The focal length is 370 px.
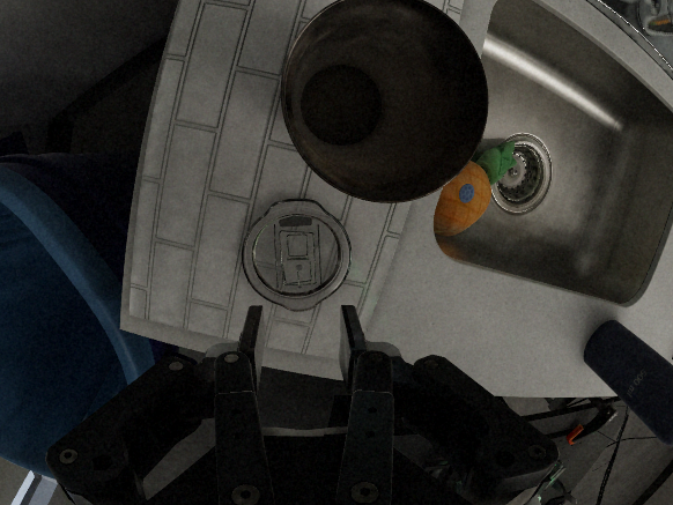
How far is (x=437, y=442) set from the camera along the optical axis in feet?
0.368

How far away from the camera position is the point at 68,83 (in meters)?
0.696

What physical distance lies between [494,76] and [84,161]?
0.646 m

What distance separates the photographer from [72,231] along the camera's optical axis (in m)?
0.334

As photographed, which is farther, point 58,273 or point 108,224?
point 58,273

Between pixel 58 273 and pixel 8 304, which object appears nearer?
pixel 8 304

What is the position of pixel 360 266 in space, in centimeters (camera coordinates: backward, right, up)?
(-31.6, 2.0, -1.2)

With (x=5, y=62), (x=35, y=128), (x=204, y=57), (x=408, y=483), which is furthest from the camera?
(x=35, y=128)

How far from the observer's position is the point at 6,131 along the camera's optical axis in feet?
2.103

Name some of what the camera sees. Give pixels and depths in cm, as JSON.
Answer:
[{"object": "silver tap spout", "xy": [649, 19], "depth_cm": 23.8}, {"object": "dark blue bottle", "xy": [642, 378], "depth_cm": 30.8}, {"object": "tumbler", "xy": [415, 128], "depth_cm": 20.4}]

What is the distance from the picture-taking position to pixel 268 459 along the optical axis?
0.083 meters

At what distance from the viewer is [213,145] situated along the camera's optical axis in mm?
264

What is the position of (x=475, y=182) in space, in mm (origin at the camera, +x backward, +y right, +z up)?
(-393, 157, 77)

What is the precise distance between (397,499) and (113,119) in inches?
50.15

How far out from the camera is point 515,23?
350mm

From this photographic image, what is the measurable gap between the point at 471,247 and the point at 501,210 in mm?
90

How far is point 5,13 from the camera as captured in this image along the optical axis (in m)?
0.299

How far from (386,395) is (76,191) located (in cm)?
49.8
